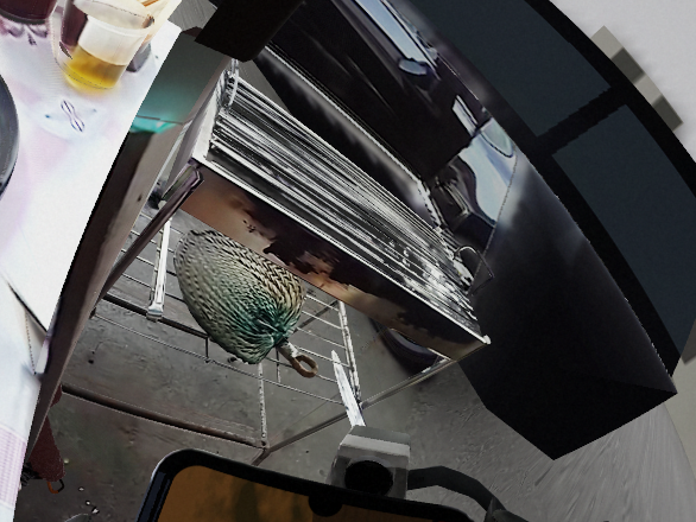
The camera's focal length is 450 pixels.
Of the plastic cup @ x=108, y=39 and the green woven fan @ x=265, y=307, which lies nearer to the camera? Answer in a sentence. The plastic cup is in front.
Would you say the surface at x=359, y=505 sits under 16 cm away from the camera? Yes.
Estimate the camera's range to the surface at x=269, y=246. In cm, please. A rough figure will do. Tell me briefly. Maybe 50 cm.
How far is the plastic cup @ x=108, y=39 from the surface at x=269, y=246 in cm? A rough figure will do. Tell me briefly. About 28 cm apart.
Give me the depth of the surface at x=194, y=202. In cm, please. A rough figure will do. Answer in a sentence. The camera is 45 cm from the surface at x=194, y=202.
